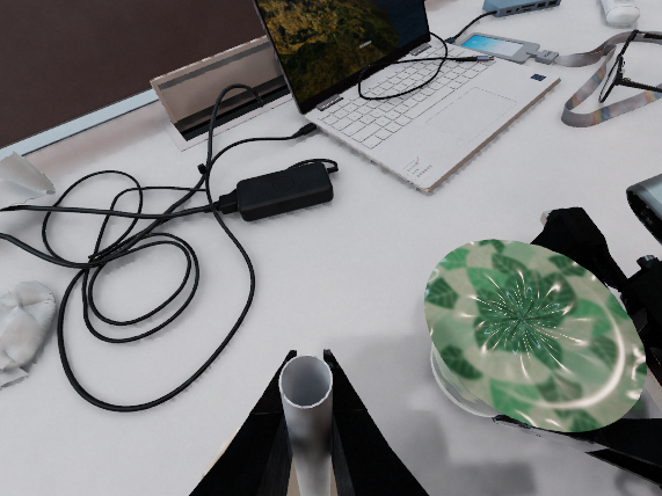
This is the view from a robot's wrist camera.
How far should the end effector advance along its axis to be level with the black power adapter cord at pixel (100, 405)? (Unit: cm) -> Looks like 9.2 centimeters.
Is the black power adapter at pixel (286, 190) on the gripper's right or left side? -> My answer: left.
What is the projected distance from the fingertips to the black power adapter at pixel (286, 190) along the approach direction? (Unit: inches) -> About 9.5 inches.
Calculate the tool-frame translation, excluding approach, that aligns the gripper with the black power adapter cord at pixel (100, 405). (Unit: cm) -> The gripper should go 15.8 centimeters to the left and 13.0 centimeters down.
